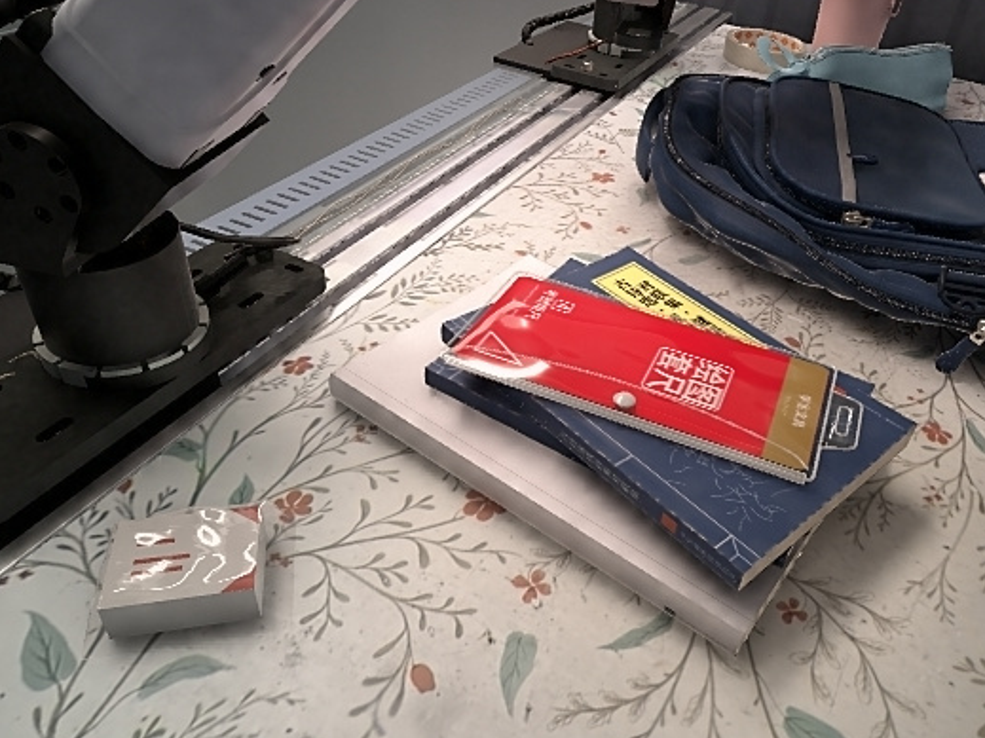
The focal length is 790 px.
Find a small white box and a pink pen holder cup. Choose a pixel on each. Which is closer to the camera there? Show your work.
Small white box: at (177, 556), depth ≈ 27.6 cm
Pink pen holder cup: at (868, 6), depth ≈ 83.5 cm
Comparison: 27.6 < 83.5
Closer: small white box
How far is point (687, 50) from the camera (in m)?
0.918
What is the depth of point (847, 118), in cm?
62.0
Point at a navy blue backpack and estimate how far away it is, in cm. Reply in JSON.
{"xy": [887, 169], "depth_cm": 54.3}
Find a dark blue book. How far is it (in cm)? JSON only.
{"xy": [703, 516], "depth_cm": 29.9}
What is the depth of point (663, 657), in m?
0.292
